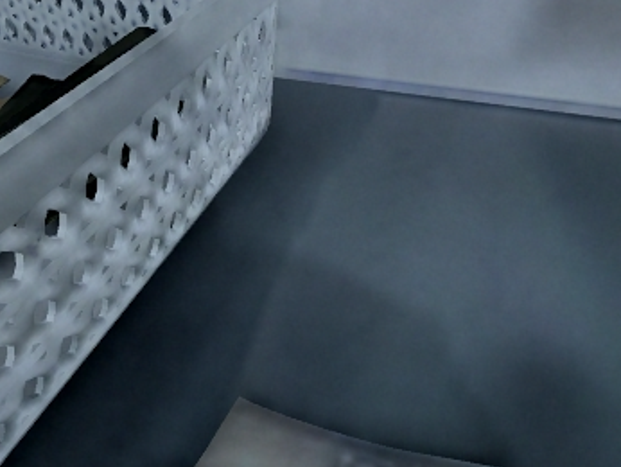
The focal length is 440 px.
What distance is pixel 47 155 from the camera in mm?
91

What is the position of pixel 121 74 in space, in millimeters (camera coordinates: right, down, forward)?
(-39, -32, 103)

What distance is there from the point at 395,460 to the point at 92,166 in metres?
0.097

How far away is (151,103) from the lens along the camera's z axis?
0.384ft

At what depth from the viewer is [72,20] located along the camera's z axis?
247 millimetres

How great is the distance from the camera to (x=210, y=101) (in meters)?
0.145

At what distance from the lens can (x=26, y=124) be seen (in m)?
0.088

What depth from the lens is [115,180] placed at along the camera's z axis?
113 mm

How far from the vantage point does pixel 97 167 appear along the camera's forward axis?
106 millimetres

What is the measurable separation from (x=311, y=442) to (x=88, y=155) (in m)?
0.084

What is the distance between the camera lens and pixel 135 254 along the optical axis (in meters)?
0.133

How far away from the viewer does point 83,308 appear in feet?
0.384

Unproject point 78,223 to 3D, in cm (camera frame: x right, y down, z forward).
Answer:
(-5.1, 0.0, 10.5)

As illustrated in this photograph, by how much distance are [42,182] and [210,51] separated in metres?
0.064

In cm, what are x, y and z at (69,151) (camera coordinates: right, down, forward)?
(-4.7, -1.5, 9.6)
